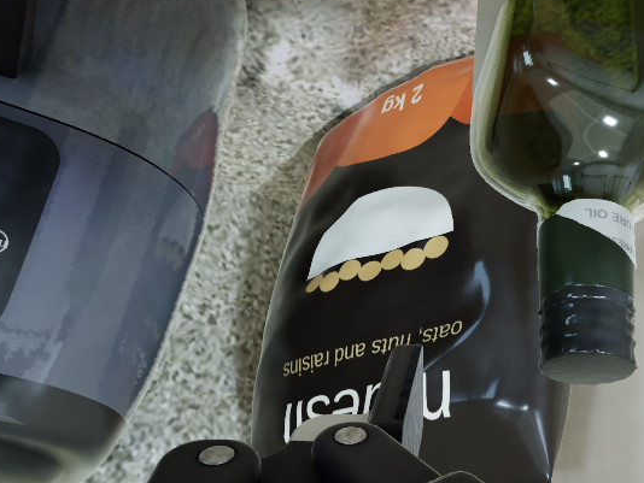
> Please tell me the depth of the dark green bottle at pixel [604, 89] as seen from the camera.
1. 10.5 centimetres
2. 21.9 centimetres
2
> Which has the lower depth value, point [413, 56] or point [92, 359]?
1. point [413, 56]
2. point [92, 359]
2
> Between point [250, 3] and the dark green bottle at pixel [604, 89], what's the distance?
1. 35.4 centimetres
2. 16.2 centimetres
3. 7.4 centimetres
1
